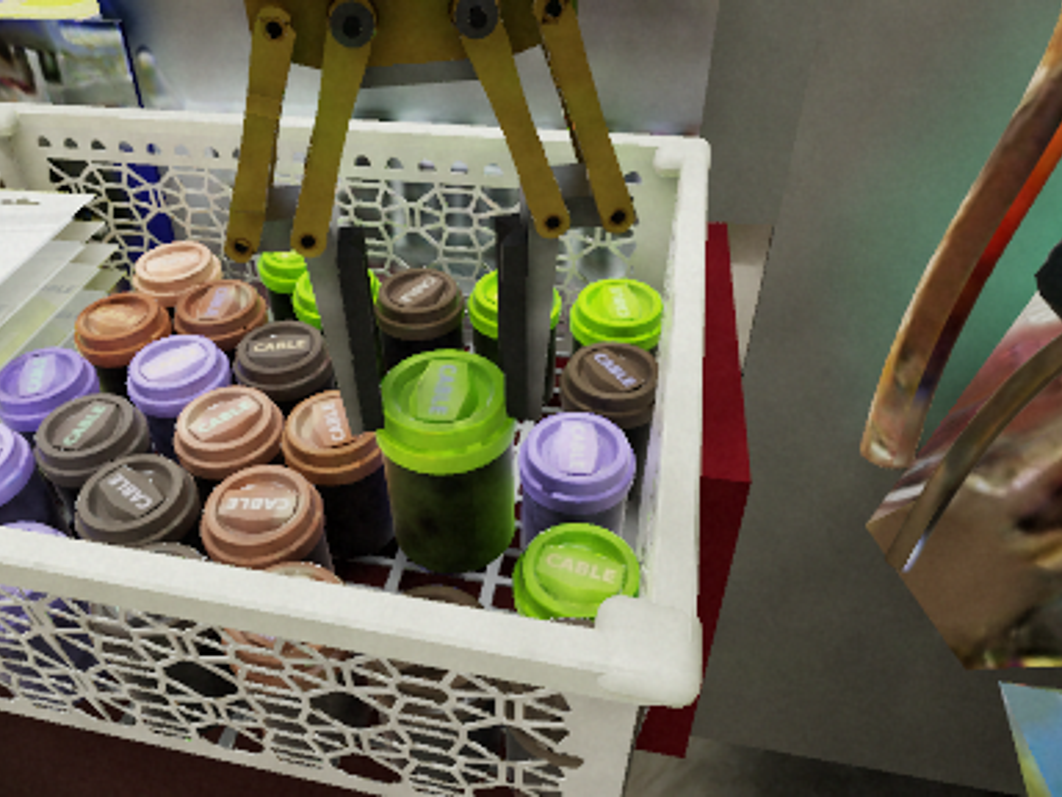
Question: Quick check: width of the green tube at [441, 449]?
A) 4.5 cm B) 21.8 cm C) 9.9 cm
Answer: A) 4.5 cm

Question: I want to know how far the white basket at [598, 668] is from the green tube at [441, 449].
A) 9.0 cm B) 5.2 cm C) 15.7 cm
Answer: A) 9.0 cm

Question: what is distance of the white basket at [598, 668] to the camera
A) 21.0 cm B) 12.2 cm
Answer: A) 21.0 cm

Question: Could you estimate how far the green tube at [441, 449] is from the camera?
A) 14.8 cm B) 27.2 cm C) 91.7 cm D) 50.0 cm
Answer: B) 27.2 cm

